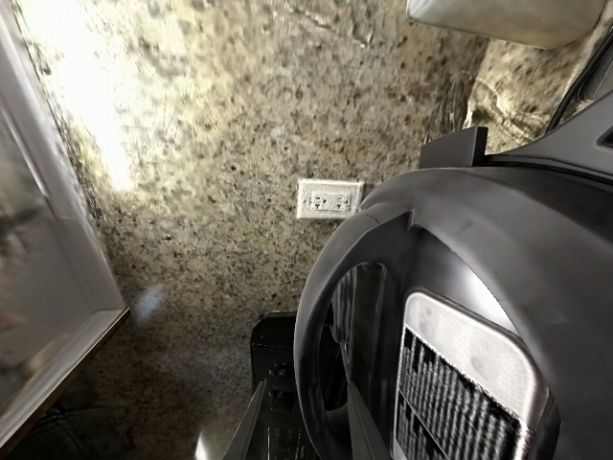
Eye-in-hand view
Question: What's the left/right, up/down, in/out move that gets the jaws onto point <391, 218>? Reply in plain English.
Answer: 1.6 inches right, 3.2 inches up and 0.3 inches forward, relative to the hand.

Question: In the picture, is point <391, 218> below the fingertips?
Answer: No.

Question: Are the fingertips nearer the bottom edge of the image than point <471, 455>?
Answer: No.

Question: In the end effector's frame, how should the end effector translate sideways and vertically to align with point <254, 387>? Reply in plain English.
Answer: To center point <254, 387> on the tool axis, the gripper moves 4.3 inches left and 10.8 inches down.

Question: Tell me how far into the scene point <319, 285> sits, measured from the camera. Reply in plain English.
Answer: Maybe 3.9 inches.

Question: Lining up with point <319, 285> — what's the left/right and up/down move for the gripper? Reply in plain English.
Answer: That's 0.3 inches right and 1.8 inches up.

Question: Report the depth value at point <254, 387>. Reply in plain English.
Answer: Point <254, 387> sits about 15.8 inches away.

